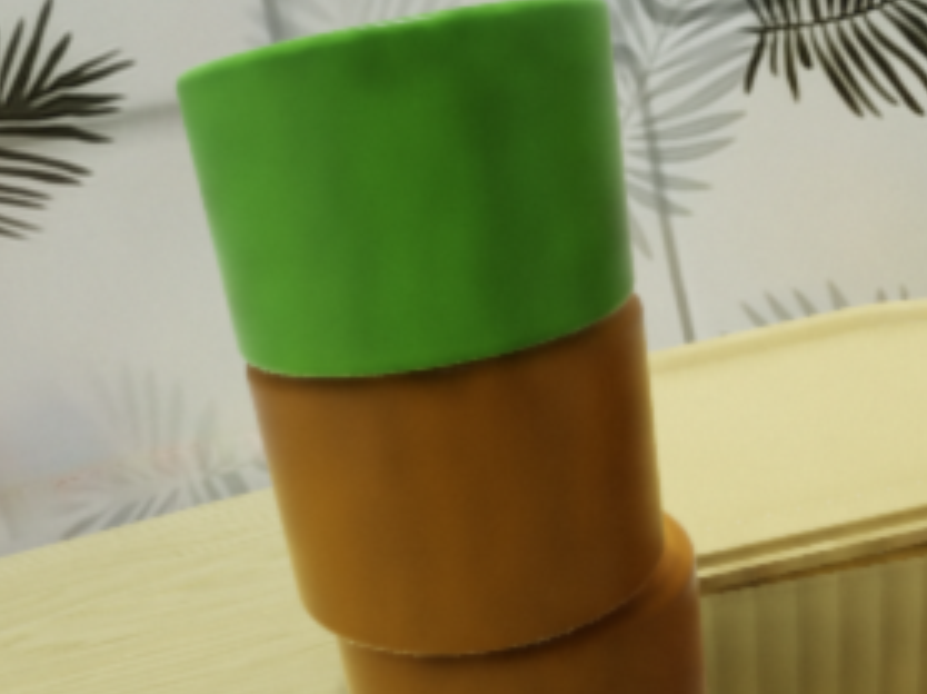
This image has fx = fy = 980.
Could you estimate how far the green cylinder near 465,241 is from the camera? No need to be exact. 10 cm.
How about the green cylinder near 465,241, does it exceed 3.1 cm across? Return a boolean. True
